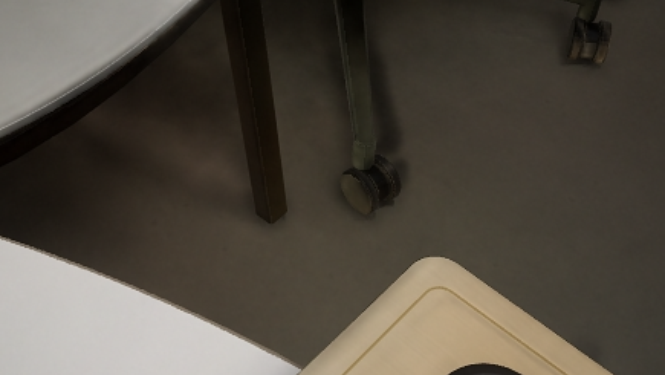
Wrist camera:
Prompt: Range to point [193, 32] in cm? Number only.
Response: 136.1

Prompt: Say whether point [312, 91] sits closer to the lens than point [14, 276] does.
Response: no

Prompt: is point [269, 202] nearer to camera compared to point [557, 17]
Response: yes

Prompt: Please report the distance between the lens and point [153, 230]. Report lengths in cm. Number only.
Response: 114.3

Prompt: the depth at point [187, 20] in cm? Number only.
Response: 77.2

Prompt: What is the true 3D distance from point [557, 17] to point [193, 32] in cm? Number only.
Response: 52.4

